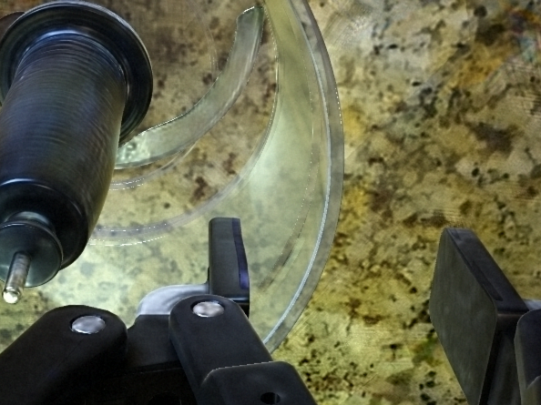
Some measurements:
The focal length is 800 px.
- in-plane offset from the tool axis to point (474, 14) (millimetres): right: 82 and up: 22
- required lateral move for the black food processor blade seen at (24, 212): left
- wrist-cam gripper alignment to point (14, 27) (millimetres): left: 106 and up: 21
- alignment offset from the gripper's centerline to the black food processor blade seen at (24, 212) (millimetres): left: 81 and down: 12
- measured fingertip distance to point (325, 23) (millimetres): 200
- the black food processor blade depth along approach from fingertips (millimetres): 53
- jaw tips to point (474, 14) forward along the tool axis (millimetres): 192
